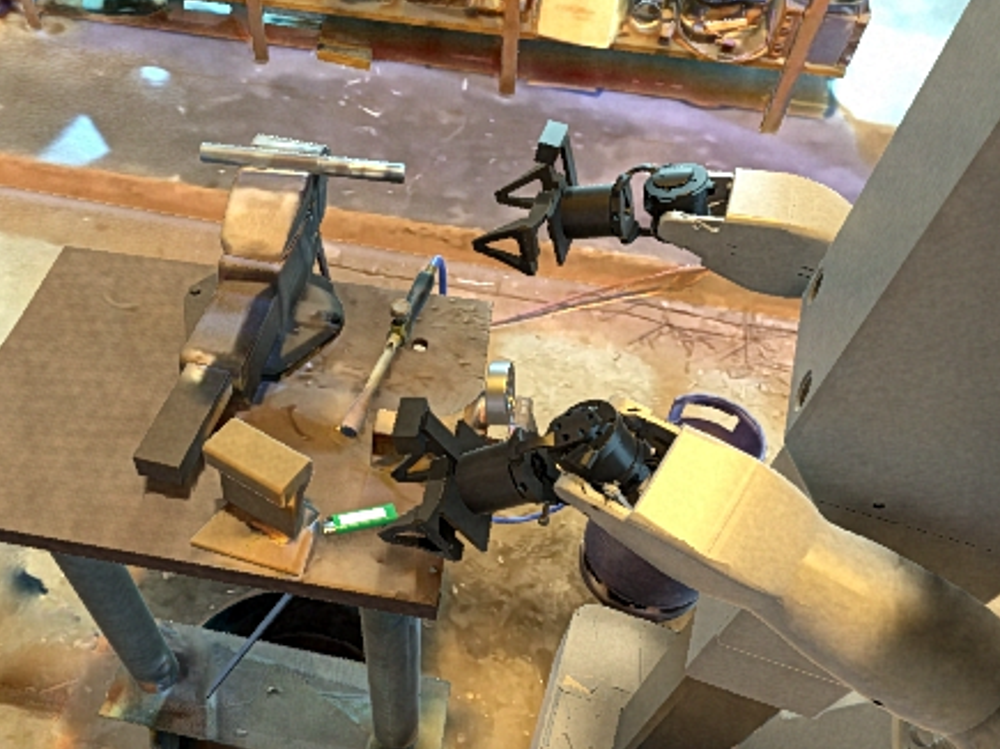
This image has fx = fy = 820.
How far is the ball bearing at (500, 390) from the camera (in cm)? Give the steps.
Physical size ≈ 6.3 cm
Edge pixels: (500, 361), (500, 425)
Apparent size = 425 - 361 = 64 px
Distance from the camera = focal length · physical size / apparent size = 820 · 6.3 / 64 = 80.7 cm
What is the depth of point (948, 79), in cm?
51.1
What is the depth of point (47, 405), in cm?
100.2
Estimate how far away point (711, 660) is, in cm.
95.1
